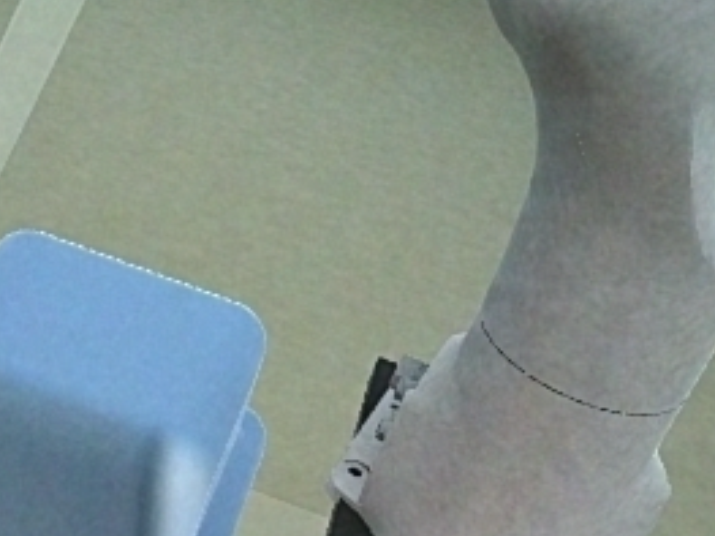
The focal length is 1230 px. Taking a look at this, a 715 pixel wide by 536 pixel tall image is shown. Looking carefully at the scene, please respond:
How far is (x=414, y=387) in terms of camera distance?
695mm

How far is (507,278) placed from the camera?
2.007 ft

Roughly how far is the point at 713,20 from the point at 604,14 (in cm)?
4.0

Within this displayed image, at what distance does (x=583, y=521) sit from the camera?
0.631 meters

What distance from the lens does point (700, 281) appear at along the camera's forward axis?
1.850 ft

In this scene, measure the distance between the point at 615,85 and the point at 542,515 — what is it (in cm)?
22.6

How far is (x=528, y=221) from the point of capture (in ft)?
1.956

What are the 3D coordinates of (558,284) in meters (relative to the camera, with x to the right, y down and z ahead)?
(0.090, 0.008, 0.581)

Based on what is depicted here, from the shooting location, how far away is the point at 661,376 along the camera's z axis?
59.1 cm

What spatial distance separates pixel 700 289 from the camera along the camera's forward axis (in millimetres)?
567

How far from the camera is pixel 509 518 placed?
24.69 inches

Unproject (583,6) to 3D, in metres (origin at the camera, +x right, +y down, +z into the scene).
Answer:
(0.083, -0.097, 0.486)

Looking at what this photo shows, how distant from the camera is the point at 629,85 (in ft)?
1.673

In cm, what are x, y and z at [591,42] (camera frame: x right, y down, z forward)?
(8.8, -8.6, 49.8)
